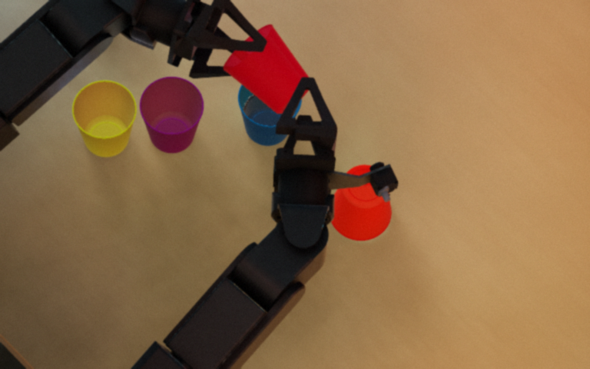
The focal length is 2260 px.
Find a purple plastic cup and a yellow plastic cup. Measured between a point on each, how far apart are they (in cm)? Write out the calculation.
Purple plastic cup: at (172, 101), depth: about 276.1 cm
Yellow plastic cup: at (105, 118), depth: about 277.9 cm
Offset across the image: about 8.6 cm
Depth offset = 277.9 - 276.1 = 1.8 cm
Straight-line distance = sqrt(offset across the image^2 + depth offset^2) = sqrt(8.6^2 + 1.8^2) = 8.8 cm
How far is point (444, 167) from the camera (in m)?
2.776
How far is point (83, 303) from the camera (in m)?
2.685
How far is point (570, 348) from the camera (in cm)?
269.2
